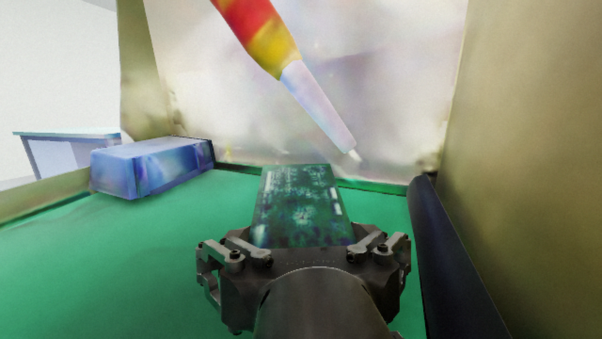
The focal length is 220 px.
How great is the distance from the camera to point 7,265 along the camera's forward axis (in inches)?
10.16

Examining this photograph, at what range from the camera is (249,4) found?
264 millimetres

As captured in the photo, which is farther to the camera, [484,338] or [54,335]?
[54,335]

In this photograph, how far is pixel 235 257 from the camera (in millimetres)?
108

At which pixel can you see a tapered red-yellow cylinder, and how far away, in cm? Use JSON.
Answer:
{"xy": [259, 28], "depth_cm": 27.5}

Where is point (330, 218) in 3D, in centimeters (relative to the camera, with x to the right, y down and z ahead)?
(3.0, 5.0, 22.1)

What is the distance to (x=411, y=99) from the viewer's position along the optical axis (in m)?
0.367

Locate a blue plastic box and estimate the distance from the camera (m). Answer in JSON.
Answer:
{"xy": [123, 181], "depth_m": 0.365}

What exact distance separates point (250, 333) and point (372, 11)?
1.505 feet

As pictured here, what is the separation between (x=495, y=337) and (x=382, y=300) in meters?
0.131

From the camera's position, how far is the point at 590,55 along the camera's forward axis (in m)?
0.114

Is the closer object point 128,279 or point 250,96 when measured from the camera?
point 128,279

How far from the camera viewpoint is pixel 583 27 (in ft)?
0.390

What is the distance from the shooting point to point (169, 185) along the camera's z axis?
16.76 inches

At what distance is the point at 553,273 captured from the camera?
0.433ft

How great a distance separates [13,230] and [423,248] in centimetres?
57.6

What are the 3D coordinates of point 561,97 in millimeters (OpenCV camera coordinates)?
(158, -44, 132)

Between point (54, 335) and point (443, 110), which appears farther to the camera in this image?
point (443, 110)

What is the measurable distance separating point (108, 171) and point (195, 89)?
24.8cm
